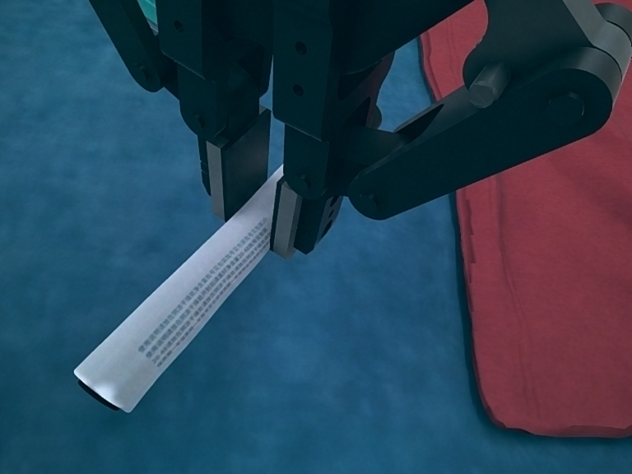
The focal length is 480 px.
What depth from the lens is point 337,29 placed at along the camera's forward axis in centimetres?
8.0

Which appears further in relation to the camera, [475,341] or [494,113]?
[475,341]

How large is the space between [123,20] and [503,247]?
19.1 cm

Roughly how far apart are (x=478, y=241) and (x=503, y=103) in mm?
162

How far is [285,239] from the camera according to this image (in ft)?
0.477

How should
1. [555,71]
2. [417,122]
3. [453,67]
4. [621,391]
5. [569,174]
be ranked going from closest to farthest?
[555,71] → [417,122] → [621,391] → [569,174] → [453,67]

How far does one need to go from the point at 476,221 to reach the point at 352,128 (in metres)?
0.135

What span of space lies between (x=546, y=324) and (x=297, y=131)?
0.159 metres

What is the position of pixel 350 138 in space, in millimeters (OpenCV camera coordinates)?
(9, -25, 119)

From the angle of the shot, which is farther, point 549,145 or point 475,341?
point 475,341

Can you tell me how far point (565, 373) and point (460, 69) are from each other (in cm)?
20.3

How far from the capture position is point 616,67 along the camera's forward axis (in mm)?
70

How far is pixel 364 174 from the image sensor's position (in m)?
0.106

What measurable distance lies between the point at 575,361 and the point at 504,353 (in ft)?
0.103

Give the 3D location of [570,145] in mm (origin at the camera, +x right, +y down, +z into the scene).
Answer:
(149, -54, 277)

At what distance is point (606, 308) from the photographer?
22.2cm

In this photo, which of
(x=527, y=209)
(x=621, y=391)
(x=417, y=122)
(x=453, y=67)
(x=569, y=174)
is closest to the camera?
(x=417, y=122)

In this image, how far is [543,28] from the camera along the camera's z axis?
0.240ft

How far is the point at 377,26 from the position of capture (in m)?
0.081

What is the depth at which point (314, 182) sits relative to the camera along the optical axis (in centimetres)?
11.7

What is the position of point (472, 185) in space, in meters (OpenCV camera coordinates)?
(0.081, -0.027, 0.246)

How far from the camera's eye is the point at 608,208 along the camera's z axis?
259mm

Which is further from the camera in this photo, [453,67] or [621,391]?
[453,67]
